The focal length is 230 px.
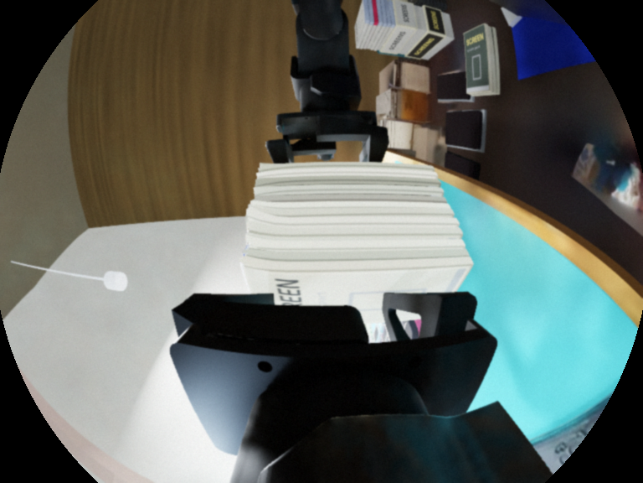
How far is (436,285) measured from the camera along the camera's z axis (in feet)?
0.49

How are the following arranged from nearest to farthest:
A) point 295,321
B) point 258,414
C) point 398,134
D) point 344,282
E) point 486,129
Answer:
point 258,414 < point 295,321 < point 344,282 < point 486,129 < point 398,134

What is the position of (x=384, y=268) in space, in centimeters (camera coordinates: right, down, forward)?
(4.0, 1.7, 13.7)

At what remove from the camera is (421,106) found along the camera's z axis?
56.4 centimetres

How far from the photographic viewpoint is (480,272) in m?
0.13

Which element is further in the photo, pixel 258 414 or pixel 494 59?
pixel 494 59

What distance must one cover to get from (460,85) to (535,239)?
1.770 ft

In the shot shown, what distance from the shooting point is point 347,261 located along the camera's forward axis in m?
0.14

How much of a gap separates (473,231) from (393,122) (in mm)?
585

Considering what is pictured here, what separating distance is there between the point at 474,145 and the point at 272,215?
1.591 ft

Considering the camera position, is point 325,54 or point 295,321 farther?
point 325,54

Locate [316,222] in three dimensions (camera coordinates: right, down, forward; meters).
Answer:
(-0.004, -0.013, 0.157)

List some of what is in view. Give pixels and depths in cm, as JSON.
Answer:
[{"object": "dark green screen box", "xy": [480, 39], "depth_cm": 24.1}]

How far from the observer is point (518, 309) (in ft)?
0.29

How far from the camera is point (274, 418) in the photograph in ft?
0.13

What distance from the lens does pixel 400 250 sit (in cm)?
14.9

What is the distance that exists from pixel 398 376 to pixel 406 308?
0.07m

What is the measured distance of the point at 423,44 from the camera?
417 mm
